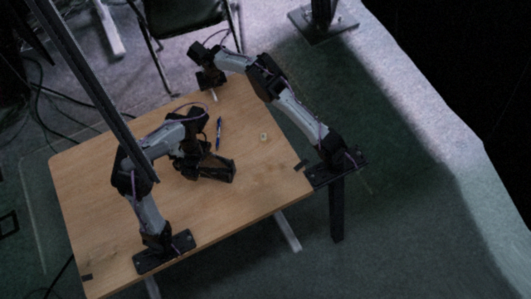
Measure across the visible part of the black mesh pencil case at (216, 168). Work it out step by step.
Actual size ≈ 8.0 cm
Endpoints: (213, 180), (221, 156)
Size in pixels = √((221 − 213)² + (180 − 156)²) = 25 px
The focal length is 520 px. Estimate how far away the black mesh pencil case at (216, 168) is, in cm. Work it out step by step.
Distance from the camera = focal length × actual size / size in pixels = 520 × 8.0 / 25 = 166.4 cm
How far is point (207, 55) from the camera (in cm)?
170.1
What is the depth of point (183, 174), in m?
1.65
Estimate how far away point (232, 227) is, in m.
1.65
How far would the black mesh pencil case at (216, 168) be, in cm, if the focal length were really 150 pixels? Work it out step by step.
Distance from the camera = focal length × actual size / size in pixels = 150 × 8.0 / 25 = 48.0 cm
